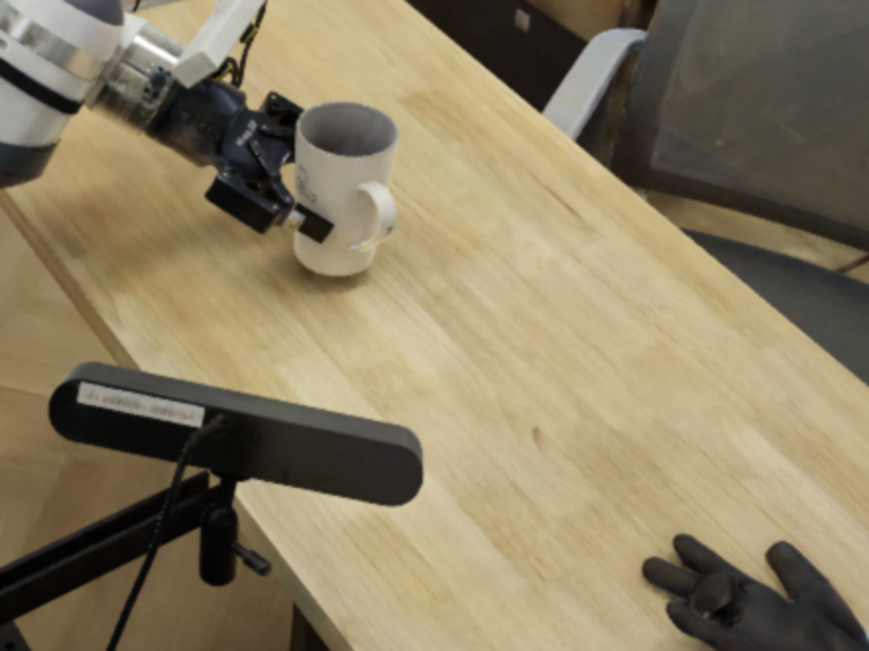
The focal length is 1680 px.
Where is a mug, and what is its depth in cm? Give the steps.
Position in the image: (352, 138)
Opposite edges: (347, 100), (347, 274)
Size in pixels = 274 - 100 = 174 px
Physical size ≈ 14.6 cm
Distance from the camera = focal length * physical size / size in pixels = 1680 * 14.6 / 174 = 141.0 cm
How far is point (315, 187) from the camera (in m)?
1.358
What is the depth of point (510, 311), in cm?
141.7
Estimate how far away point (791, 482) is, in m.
1.286
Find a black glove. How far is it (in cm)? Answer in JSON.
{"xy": [759, 618], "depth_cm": 115.5}
